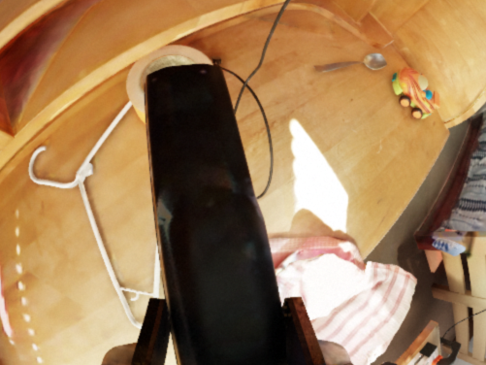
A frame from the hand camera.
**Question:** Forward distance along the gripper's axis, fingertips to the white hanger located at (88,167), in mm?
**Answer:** 210

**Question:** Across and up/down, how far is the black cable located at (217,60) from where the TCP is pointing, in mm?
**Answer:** left by 2, then up by 151

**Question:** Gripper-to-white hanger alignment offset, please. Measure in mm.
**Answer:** left by 183, then up by 9

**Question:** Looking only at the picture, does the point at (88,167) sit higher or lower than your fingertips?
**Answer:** higher

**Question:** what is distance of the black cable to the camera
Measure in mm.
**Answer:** 307

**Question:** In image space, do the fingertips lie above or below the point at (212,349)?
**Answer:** above

